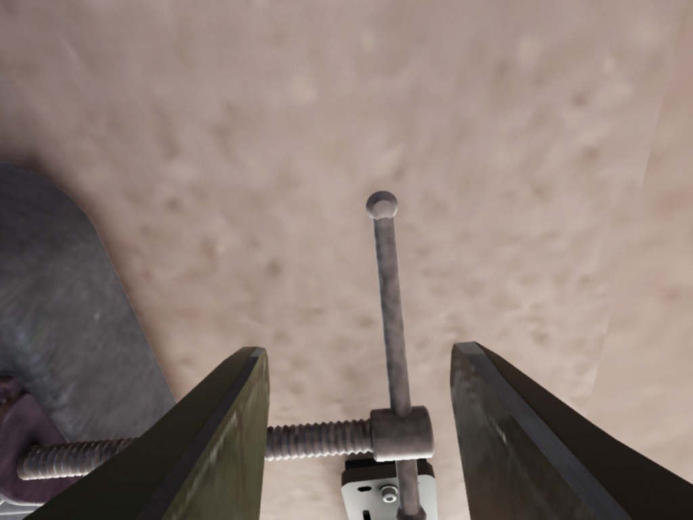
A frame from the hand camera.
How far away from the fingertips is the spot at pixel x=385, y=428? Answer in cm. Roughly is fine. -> Around 7 cm
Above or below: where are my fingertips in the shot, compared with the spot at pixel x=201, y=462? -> Above
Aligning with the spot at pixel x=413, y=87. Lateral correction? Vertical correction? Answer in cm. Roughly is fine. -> 3 cm to the right and 9 cm up
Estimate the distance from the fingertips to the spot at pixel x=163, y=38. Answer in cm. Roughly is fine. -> Around 17 cm
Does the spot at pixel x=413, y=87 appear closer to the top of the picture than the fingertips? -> Yes
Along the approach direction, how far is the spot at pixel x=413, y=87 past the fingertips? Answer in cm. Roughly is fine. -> Around 11 cm
